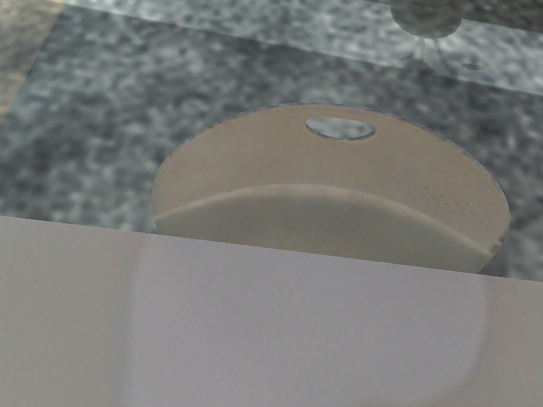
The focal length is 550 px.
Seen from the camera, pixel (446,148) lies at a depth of 0.626 meters.
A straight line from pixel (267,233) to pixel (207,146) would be 0.249 meters long.
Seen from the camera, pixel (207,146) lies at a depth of 0.635 meters.
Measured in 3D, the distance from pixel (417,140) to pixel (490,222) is 0.134 meters.
